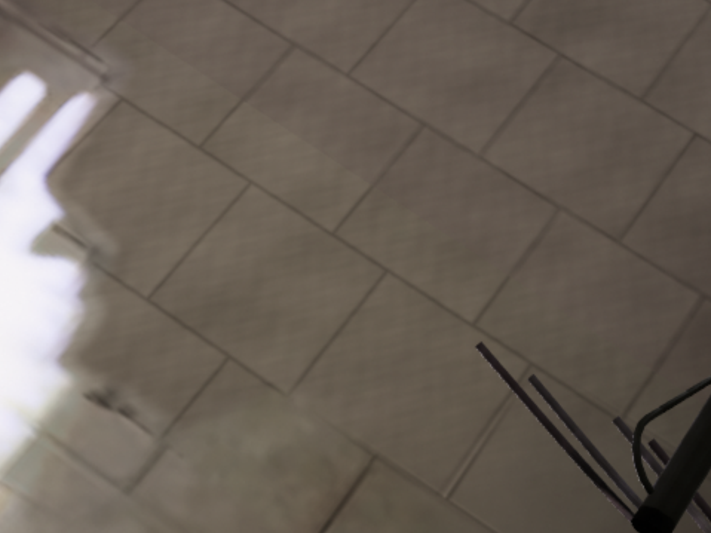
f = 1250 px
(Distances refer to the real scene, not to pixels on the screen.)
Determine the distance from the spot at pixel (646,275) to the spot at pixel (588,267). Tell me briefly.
Approximately 0.11 m.

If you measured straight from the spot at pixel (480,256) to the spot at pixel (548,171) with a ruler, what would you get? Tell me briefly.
Roughly 0.23 m.

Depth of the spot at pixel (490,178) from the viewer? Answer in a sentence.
The depth is 2.36 m.

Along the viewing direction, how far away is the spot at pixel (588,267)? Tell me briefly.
Roughly 2.29 m from the viewpoint.

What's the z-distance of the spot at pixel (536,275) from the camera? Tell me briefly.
2.28 m or so.

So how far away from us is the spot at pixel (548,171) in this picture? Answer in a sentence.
It's roughly 2.38 m from the lens.

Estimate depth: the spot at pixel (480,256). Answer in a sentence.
The depth is 2.29 m.

